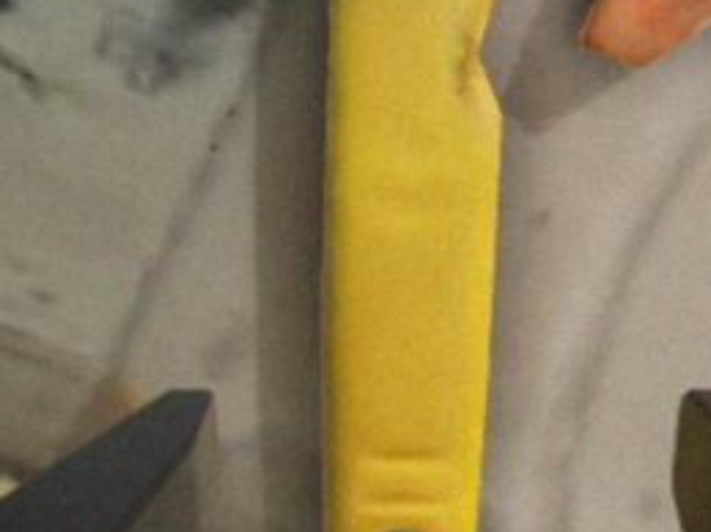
The range from the camera to the surface at (470, 360) is 17 centimeters.
The range from the camera to the surface at (429, 207) is 16 centimeters.
The range from the camera to the yellow handled knife at (440, 242) is 16 centimeters.
The range from the camera to the surface at (122, 311) is 18 centimeters.
The range from the camera to the surface at (193, 154) is 17 centimeters.
The range from the camera to the surface at (657, 429) is 19 centimeters.
The vector from the yellow handled knife at (440, 242) to the surface at (122, 311) has a length of 5 centimeters.
